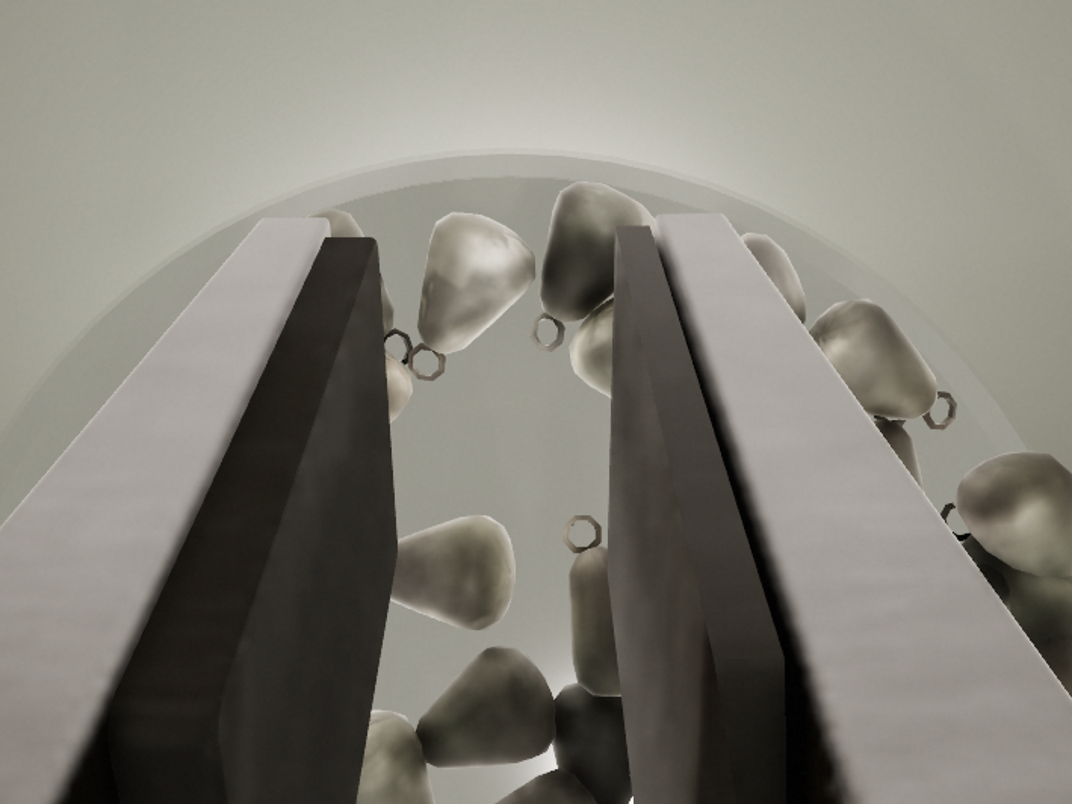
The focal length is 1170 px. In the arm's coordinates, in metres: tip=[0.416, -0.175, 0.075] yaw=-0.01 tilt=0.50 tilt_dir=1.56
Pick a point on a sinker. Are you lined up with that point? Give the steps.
Sinker: at (464, 562)
Where the gripper would land: (503, 407)
Error right in the picture ~ -0.003 m
Error up in the picture ~ -0.011 m
Picture right, in the arm's axes = (cos(yaw), sin(yaw)) = (cos(-0.01), sin(-0.01)) = (1.000, -0.010)
Picture up, in the arm's axes = (-sin(yaw), cos(yaw)) = (0.010, 1.000)
Move = error right * picture right + error up * picture up = -0.003 * (1.000, -0.010) + (-0.011) * (0.010, 1.000) = (-0.003, -0.011) m
Target = tip + move = (0.416, -0.175) + (-0.003, -0.011) = (0.413, -0.186) m
Distance to move = sqrt((-0.003)**2 + (-0.011)**2) = 0.011 m
Lined up (within 0.02 m)? 0.011 < 0.02, so yes
